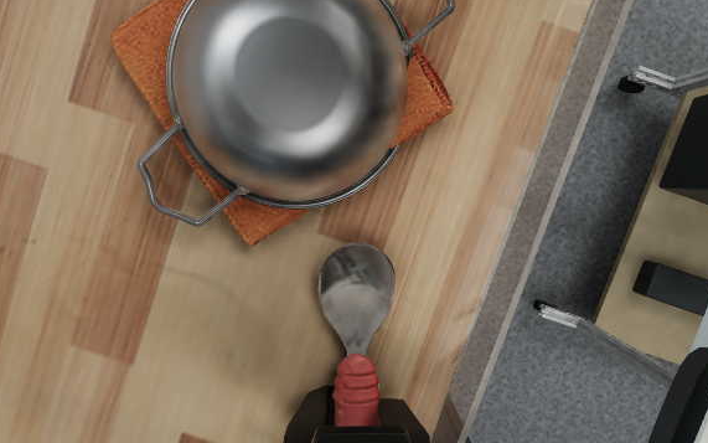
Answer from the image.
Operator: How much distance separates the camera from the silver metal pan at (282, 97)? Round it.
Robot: around 13 cm
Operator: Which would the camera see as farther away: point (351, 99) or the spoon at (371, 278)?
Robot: the spoon at (371, 278)
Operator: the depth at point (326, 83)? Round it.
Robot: around 13 cm
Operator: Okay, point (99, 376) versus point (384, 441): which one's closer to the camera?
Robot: point (384, 441)
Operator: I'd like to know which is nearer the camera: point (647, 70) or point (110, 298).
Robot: point (110, 298)
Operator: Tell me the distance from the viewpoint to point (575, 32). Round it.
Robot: around 17 cm
